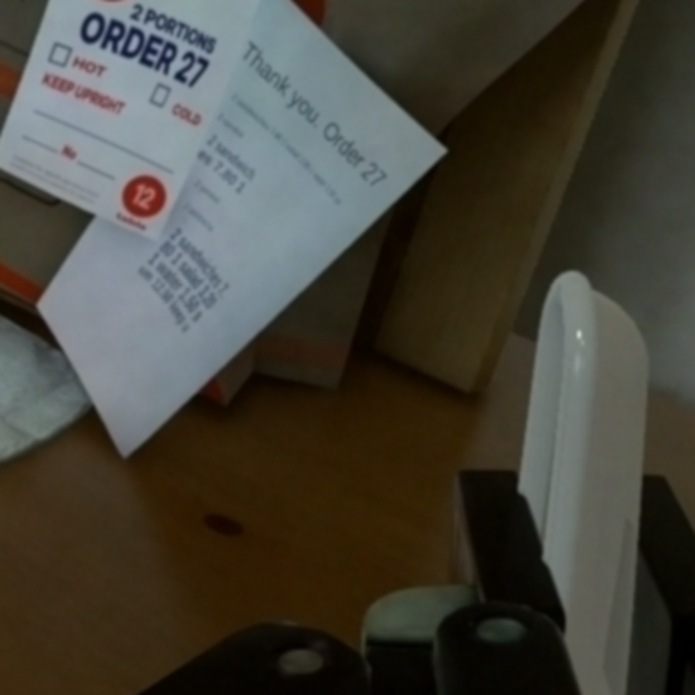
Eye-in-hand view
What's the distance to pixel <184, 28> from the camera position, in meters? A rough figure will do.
0.43 meters
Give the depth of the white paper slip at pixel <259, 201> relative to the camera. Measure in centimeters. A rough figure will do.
41 centimeters
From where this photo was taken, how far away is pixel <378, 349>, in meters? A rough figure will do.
0.53 meters
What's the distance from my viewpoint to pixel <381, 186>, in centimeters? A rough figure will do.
38 centimeters
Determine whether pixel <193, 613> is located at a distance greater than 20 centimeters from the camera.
Yes
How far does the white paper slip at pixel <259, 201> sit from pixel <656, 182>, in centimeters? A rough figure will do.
25 centimeters
